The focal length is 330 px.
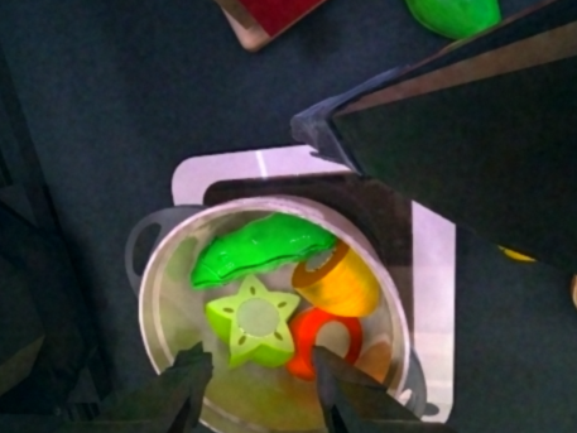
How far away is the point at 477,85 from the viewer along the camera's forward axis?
0.028m

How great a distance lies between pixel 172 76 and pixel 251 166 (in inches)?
3.60

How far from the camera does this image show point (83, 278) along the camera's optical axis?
10.41 inches

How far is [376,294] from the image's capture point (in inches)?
6.10

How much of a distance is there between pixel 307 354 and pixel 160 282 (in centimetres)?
7.8

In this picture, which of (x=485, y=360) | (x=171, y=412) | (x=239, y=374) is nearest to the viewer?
(x=171, y=412)

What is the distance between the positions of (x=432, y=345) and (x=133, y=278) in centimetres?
15.9

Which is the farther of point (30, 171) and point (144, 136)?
point (30, 171)

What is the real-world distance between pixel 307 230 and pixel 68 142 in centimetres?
20.6

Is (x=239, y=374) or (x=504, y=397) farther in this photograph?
(x=504, y=397)

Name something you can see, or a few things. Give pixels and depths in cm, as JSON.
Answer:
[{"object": "starfruit", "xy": [235, 316], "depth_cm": 16.1}]

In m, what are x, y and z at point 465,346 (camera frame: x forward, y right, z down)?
(0.213, 0.110, 0.081)

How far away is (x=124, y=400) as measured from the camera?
9.8 cm

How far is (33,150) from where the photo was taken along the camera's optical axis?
24.9 centimetres

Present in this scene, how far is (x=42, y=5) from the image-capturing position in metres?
0.219

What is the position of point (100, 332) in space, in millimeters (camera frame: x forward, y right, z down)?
(275, -164, 101)

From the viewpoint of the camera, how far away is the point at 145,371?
0.274m

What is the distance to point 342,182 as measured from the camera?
0.171 meters
